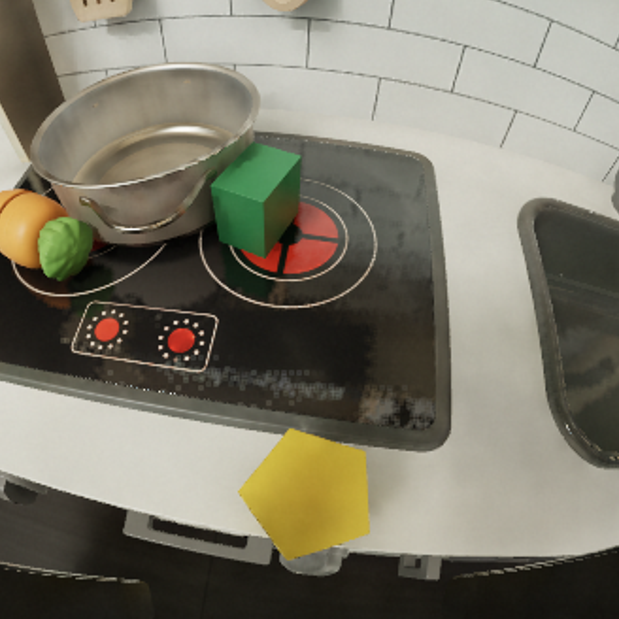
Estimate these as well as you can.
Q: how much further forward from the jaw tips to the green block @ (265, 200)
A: Around 103mm.
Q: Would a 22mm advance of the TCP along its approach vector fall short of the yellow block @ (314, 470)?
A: Yes.
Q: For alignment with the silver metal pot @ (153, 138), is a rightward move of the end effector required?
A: No.
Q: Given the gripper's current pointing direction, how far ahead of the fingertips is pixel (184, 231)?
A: Around 128mm.
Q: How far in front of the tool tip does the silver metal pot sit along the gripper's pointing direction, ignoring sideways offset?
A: Around 196mm.
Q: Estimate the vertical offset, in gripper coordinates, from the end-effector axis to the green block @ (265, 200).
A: Up 107mm.
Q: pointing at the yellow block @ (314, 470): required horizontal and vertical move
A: Right 5mm, up 19mm.
